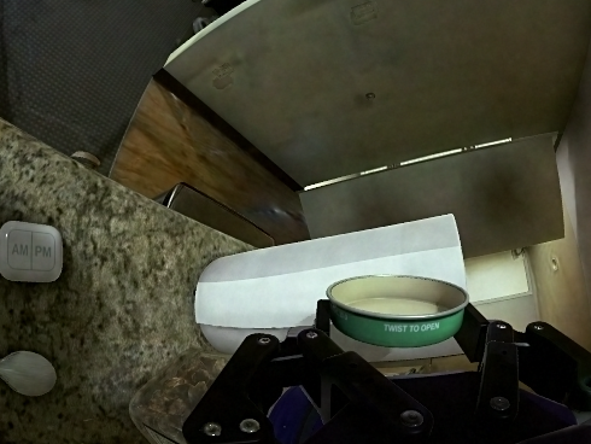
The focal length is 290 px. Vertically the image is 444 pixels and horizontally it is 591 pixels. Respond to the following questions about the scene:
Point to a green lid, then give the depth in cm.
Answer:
(379, 307), 15.6 cm

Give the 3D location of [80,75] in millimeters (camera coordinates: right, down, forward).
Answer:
(-1050, -687, 970)

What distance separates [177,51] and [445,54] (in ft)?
4.787

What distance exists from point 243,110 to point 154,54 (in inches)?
27.05

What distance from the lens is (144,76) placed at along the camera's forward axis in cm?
132.2

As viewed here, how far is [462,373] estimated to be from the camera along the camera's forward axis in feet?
0.242

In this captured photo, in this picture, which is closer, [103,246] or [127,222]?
[103,246]

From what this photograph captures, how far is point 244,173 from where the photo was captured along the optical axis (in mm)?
2029

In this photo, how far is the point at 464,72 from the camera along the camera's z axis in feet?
4.128

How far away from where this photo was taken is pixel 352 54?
4.178 ft

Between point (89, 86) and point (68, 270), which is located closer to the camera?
point (68, 270)

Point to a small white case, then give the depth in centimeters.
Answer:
[30, 250], 14.9 centimeters

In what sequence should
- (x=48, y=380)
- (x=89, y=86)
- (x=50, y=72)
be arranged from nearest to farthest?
(x=48, y=380), (x=50, y=72), (x=89, y=86)

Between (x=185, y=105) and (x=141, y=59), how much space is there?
414 millimetres

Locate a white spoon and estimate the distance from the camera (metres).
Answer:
(36, 368), 0.134 metres

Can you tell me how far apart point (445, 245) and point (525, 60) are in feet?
5.680

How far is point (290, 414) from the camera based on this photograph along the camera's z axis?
15.7 cm

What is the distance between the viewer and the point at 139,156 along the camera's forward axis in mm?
1276

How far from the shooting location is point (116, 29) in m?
1.132

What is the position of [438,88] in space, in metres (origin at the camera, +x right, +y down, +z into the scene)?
(0.827, -0.796, 1.406)
